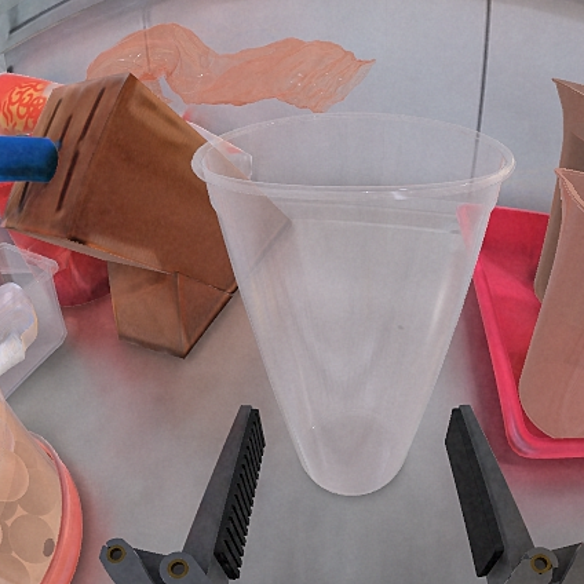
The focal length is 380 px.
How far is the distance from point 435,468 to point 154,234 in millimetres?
204

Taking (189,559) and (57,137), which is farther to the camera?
(57,137)

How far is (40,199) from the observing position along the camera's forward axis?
6.59 inches

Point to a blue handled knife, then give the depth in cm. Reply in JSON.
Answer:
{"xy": [26, 153], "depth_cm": 14.9}

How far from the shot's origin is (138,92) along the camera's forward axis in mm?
172

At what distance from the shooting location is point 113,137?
6.55 inches

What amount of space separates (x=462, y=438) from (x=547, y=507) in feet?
0.315

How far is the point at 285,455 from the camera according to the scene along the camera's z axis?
19.5 cm

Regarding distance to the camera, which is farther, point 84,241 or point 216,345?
point 216,345

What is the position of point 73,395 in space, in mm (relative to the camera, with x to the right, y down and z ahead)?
(-163, 72, 242)

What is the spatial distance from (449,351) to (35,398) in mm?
311

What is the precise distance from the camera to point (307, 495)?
0.174m

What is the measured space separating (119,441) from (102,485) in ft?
0.103

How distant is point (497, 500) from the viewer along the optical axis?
0.294 ft

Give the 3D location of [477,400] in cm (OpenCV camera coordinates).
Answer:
(11.2, 6.6, 20.7)

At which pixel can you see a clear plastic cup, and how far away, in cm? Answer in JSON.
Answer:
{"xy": [358, 299], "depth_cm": 8.3}

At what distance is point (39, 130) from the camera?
0.181 metres

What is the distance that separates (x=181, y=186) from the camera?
0.743 ft

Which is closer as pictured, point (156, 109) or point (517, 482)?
point (517, 482)
